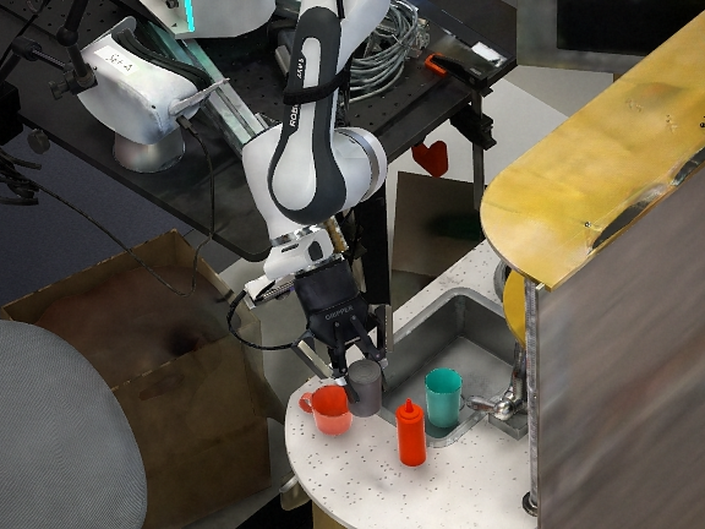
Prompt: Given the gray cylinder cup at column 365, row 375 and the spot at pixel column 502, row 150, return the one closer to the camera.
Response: the gray cylinder cup at column 365, row 375

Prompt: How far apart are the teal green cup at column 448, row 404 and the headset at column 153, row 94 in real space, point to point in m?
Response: 0.55 m

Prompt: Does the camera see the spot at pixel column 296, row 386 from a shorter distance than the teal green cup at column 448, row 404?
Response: no

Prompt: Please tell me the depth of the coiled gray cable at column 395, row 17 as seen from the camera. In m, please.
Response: 4.89 m

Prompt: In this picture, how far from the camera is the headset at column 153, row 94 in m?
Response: 4.66 m

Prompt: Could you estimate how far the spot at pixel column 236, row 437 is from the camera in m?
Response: 5.20 m

